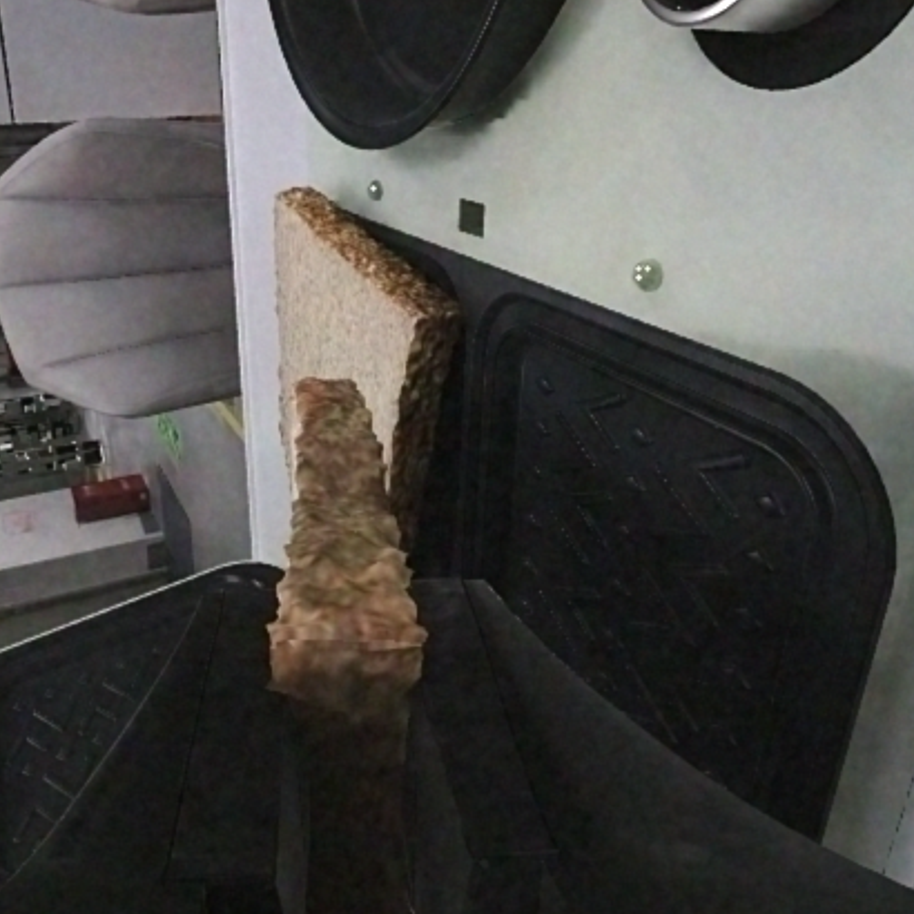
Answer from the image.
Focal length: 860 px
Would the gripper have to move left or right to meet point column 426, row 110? Right
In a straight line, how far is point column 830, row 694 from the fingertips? Approximately 9.3 cm
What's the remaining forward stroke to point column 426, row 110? Approximately 11.4 cm
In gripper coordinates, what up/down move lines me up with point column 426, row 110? 6.7 cm up
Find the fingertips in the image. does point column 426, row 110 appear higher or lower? Higher
